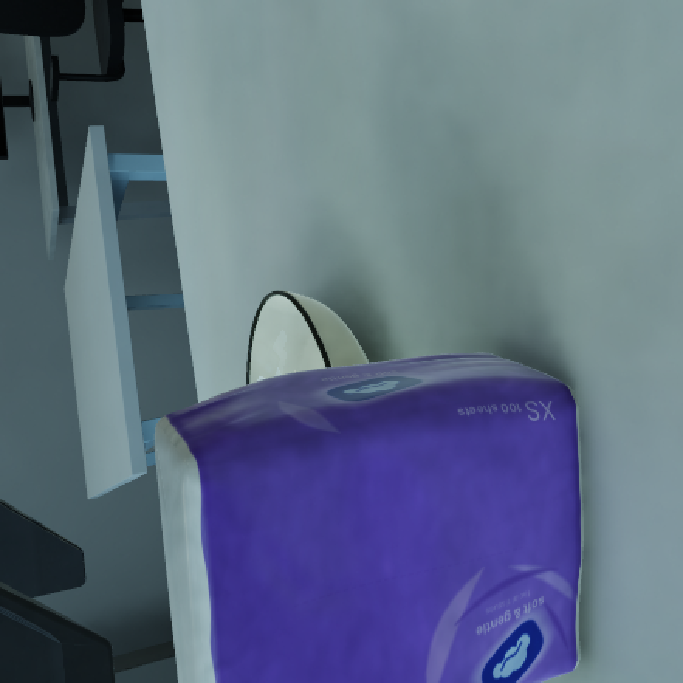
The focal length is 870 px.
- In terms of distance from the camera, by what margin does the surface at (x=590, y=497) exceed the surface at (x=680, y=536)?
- 3.8 cm
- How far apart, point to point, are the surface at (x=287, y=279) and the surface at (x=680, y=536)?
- 35.8 cm
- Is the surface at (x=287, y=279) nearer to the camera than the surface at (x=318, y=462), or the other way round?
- the surface at (x=318, y=462)
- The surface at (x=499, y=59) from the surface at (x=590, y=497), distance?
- 15.0 cm
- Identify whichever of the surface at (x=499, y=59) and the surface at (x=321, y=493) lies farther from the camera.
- the surface at (x=499, y=59)
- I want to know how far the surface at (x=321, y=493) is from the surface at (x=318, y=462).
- 0.9 cm
